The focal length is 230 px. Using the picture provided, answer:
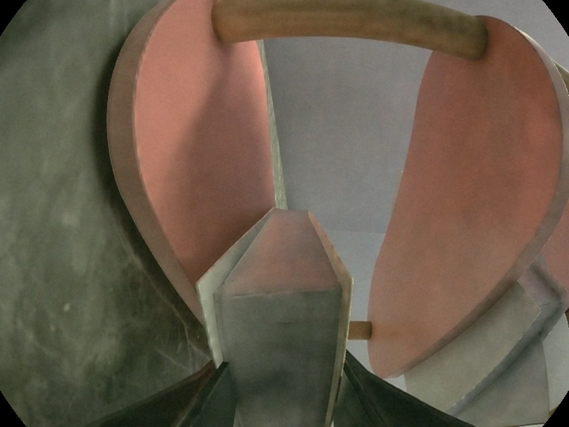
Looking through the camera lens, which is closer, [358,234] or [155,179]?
[155,179]

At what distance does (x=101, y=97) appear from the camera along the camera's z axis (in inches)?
2.61

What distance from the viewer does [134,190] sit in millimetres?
71

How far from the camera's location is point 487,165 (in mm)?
89

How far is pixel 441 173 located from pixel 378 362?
230mm

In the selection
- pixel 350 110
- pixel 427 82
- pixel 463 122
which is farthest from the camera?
pixel 350 110

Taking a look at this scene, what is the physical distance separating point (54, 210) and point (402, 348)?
0.26 meters

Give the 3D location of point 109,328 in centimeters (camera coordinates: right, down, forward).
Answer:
(-8.1, 5.4, 7.6)

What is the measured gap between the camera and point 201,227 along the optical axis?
11.2cm

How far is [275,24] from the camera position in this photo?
89 mm

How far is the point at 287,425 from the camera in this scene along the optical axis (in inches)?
3.05

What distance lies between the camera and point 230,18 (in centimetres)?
8.6

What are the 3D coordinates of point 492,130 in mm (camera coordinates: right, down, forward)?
(110, -44, 81)

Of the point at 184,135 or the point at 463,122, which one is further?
the point at 463,122

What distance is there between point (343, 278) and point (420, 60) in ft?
1.35

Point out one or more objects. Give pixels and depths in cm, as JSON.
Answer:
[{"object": "white book", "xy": [506, 336], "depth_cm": 6.8}]

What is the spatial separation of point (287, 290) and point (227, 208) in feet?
0.29

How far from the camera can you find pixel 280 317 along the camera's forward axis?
0.227ft
